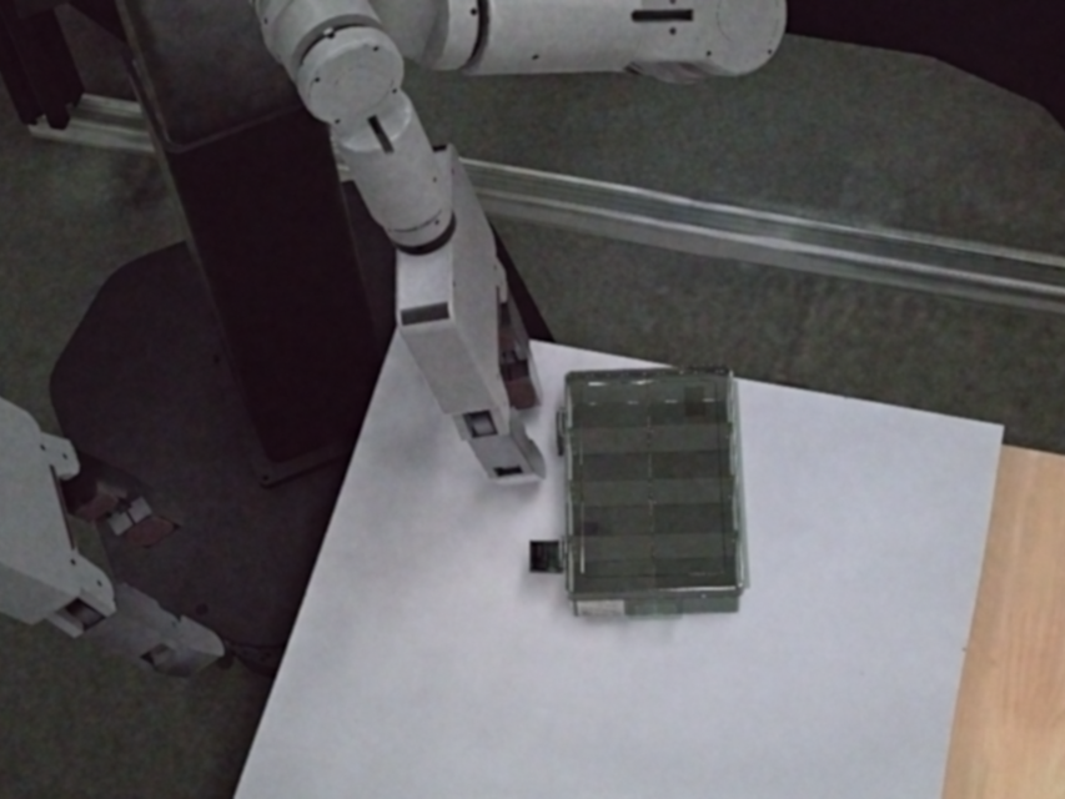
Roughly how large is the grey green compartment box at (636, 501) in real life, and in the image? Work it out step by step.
Real size: about 20.2 cm
Opposite edges: (631, 368), (641, 620)
Size in pixels = sqrt((641 - 631)^2 + (620 - 368)^2) = 252 px
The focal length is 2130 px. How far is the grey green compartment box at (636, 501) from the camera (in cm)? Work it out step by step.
Depth = focal length * real size / size in pixels = 2130 * 20.2 / 252 = 170.7 cm
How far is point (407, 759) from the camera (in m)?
1.565
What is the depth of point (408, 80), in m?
2.825
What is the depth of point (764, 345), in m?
2.548
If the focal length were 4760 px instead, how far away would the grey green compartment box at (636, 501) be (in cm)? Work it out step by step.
Depth = focal length * real size / size in pixels = 4760 * 20.2 / 252 = 381.6 cm
